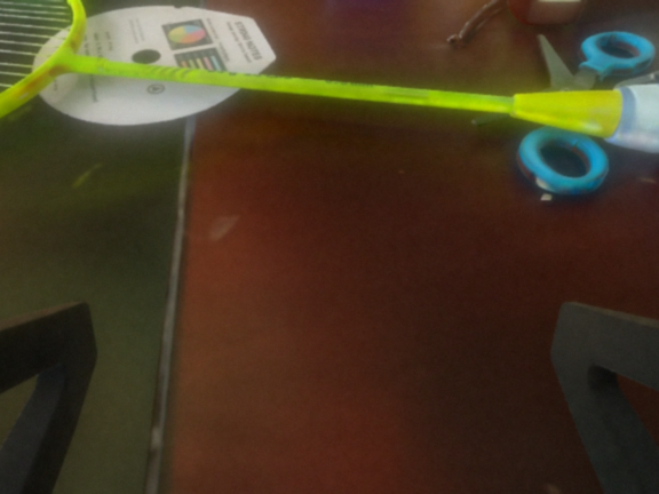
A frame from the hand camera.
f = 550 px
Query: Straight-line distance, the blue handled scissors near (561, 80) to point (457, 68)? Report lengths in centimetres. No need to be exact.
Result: 5
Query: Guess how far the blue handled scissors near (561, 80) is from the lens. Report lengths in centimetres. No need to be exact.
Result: 28
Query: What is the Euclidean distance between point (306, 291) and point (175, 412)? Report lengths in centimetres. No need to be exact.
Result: 6
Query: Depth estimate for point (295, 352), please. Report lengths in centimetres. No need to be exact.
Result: 18
